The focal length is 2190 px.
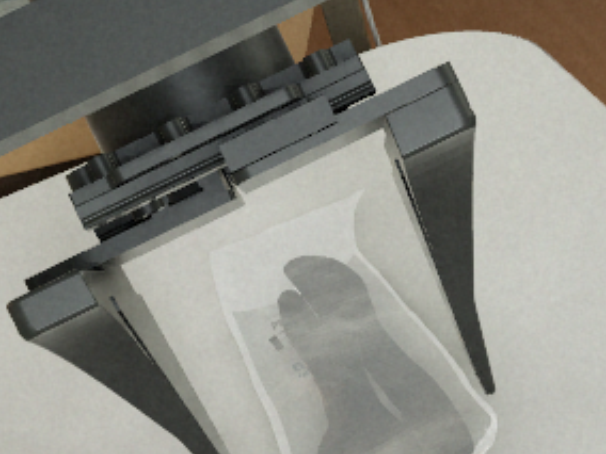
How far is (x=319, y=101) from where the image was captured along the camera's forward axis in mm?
538

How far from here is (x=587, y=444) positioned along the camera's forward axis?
2.031 feet

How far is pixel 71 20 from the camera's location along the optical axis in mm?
492

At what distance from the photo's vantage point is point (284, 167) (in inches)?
21.87

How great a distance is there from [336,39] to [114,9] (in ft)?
1.635

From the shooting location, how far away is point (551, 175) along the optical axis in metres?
0.751

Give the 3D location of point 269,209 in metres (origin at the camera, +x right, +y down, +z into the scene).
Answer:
(-0.012, -0.006, 0.796)

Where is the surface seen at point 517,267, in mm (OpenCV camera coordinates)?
(70, 13, 709)

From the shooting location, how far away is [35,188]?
0.874 metres

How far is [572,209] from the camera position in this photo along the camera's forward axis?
0.728 m

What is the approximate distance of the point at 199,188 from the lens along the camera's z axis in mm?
617

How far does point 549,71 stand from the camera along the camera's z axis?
32.11 inches

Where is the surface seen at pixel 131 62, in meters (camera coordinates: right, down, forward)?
(-0.038, -0.037, 0.491)
